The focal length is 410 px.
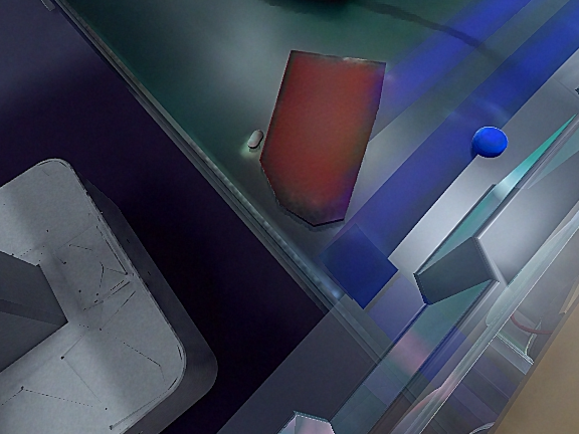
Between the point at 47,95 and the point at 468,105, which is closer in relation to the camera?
the point at 468,105

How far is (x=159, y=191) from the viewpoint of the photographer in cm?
100.2

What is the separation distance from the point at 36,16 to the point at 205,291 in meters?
1.119

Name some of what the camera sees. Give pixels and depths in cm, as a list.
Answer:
- orange-red block (321,98): 15.5 cm

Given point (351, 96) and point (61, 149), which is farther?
point (61, 149)

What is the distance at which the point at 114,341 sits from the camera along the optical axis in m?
0.624

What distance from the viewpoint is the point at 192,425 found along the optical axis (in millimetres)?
799

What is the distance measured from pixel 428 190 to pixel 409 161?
0.042 ft

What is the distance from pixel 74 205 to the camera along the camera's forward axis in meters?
0.722

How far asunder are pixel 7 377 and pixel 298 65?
2.274 ft

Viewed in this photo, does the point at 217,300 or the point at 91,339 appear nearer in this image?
the point at 91,339

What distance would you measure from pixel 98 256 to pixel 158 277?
0.140 metres

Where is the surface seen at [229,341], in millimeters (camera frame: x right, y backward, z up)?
(-122, -851, -253)

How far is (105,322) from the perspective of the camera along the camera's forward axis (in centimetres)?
63.7

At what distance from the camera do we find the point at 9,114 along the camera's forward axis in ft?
3.755

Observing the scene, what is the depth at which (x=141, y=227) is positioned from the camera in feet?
3.178

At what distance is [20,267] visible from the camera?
2.034 feet

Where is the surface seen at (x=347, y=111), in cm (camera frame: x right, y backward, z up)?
(2.2, -15.1, 4.0)
